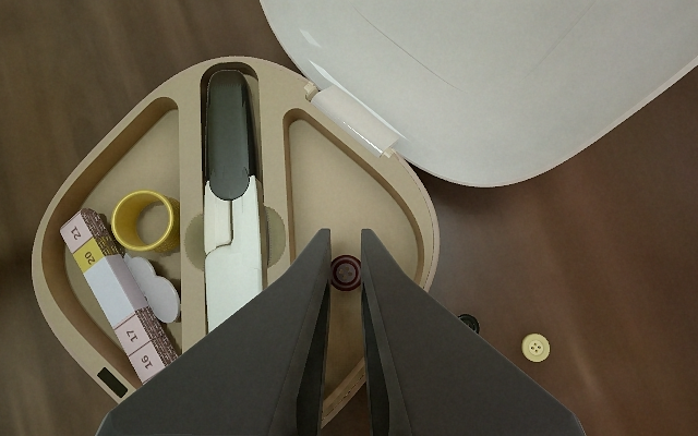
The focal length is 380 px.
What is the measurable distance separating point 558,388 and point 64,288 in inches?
7.48

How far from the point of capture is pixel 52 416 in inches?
6.22

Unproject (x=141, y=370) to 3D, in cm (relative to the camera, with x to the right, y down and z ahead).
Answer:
(-6.6, 4.8, 12.1)

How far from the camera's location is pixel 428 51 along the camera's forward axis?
0.12 meters

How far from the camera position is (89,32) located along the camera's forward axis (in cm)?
18.1

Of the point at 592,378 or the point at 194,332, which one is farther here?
the point at 592,378

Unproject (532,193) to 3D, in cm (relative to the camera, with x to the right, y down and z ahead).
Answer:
(8.1, -1.1, 16.9)

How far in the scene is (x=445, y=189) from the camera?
170 millimetres

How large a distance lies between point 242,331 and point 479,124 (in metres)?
0.10

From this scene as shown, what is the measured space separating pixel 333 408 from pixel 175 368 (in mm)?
79

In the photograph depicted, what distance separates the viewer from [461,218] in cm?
16.8

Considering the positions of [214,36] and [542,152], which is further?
[214,36]

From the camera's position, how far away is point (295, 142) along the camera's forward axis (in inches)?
5.43

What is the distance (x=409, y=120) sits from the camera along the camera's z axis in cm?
13.9

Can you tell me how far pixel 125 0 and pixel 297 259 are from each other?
0.18 m

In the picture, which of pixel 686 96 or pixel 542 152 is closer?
pixel 542 152

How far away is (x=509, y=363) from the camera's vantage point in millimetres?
51
